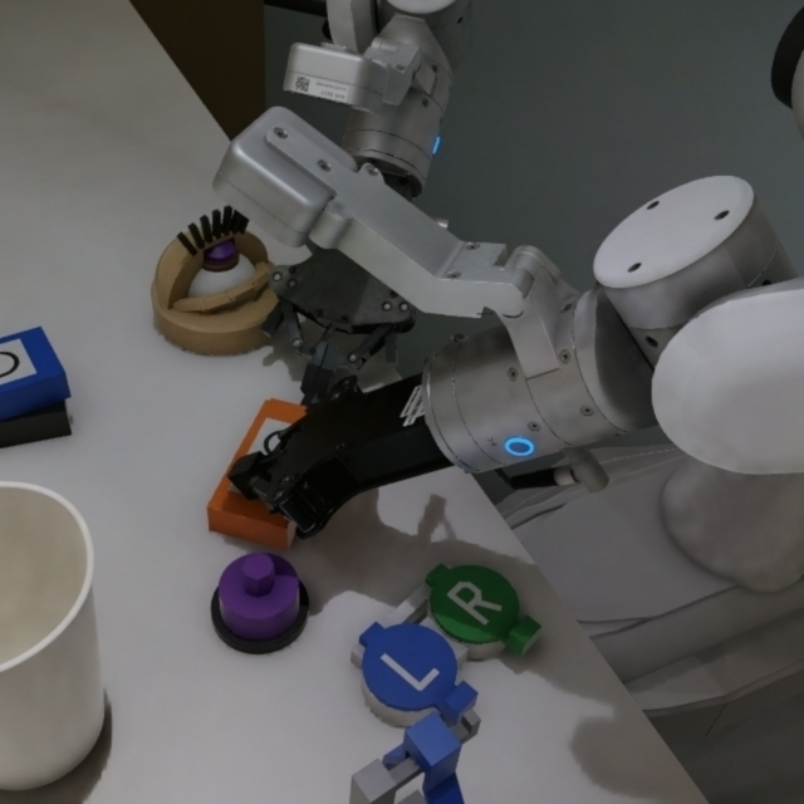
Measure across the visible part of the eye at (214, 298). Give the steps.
Real size ≈ 8.3 cm
Edges: (209, 219), (218, 354)
Size in the image = √((218 − 209)² + (354 − 219)²) = 135 px
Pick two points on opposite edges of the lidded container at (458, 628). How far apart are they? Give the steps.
Real size ≈ 9.3 cm
Edges: (375, 712), (508, 580)
Size in the image = √((508 − 375)² + (712 − 580)²) = 187 px
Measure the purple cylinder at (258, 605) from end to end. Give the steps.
Real size ≈ 4.2 cm
Edges: (258, 552), (258, 639)
Size in the image = 639 − 552 = 87 px
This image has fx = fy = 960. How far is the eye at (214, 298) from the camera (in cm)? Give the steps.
Depth = focal length × real size / size in the image = 960 × 8.3 / 135 = 59.0 cm
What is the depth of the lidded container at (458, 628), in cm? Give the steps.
Depth = focal length × real size / size in the image = 960 × 9.3 / 187 = 47.7 cm
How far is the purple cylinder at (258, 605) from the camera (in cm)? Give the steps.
Depth = focal length × real size / size in the image = 960 × 4.2 / 87 = 46.3 cm
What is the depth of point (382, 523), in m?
0.521
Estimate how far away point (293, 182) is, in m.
0.354
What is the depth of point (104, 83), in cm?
84.7
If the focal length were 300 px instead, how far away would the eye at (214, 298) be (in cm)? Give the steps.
Depth = focal length × real size / size in the image = 300 × 8.3 / 135 = 18.4 cm
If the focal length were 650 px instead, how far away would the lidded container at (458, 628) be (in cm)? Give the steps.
Depth = focal length × real size / size in the image = 650 × 9.3 / 187 = 32.3 cm
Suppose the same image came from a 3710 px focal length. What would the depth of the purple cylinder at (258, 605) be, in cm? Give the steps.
Depth = focal length × real size / size in the image = 3710 × 4.2 / 87 = 179.1 cm
